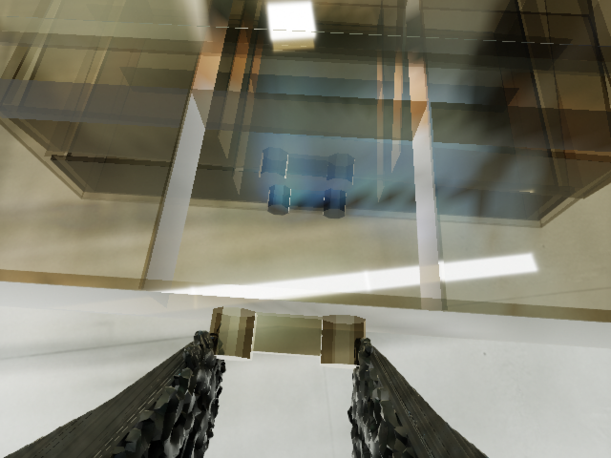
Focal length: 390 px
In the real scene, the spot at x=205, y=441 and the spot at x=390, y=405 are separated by 4.4cm, point to point.
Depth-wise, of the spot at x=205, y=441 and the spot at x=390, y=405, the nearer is the spot at x=390, y=405.
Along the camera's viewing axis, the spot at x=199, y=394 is 7.7cm out.
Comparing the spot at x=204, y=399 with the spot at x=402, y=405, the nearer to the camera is the spot at x=402, y=405.
